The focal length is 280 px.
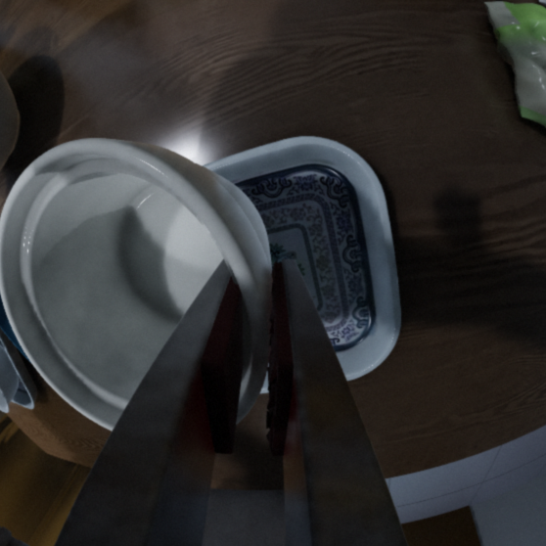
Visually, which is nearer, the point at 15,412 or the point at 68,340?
the point at 68,340

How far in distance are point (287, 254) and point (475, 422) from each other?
0.25m

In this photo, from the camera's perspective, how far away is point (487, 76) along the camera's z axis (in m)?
0.12

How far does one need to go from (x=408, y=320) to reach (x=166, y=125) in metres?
0.21

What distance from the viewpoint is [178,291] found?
0.385ft

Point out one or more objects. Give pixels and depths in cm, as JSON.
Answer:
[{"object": "green white package", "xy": [523, 107], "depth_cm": 10.8}]

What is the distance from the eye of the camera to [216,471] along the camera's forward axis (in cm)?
26.1

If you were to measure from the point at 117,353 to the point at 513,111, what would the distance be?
0.27 meters

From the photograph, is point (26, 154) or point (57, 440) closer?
point (26, 154)

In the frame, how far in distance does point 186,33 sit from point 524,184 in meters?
0.25

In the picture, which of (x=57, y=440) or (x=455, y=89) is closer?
(x=455, y=89)

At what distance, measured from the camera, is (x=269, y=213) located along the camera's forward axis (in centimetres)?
16.1

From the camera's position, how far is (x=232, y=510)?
257mm

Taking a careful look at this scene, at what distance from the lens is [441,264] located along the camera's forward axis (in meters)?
0.16

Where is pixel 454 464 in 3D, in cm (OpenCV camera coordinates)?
(115.3, 116.8, 118.6)

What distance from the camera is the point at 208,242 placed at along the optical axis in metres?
0.11

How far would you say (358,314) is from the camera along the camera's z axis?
17.4cm

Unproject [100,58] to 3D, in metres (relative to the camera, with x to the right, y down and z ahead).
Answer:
(-0.129, -0.168, 0.140)
